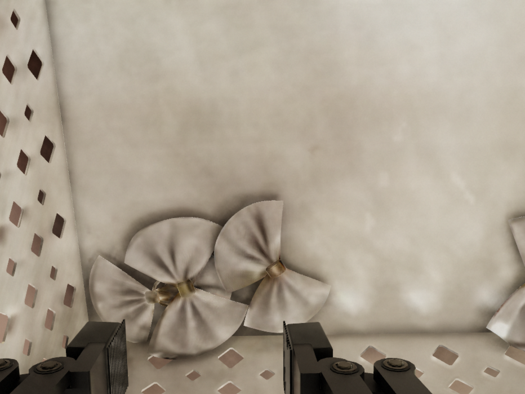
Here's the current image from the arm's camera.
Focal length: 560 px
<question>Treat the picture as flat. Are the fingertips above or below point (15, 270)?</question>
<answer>The fingertips appear below point (15, 270) in the picture.</answer>
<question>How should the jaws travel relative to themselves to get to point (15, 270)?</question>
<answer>5 centimetres left, 2 centimetres up and 1 centimetre forward to reach point (15, 270).</answer>
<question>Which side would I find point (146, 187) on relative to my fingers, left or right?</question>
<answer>Easy: left.</answer>
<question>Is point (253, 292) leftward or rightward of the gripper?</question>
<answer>Easy: right.</answer>
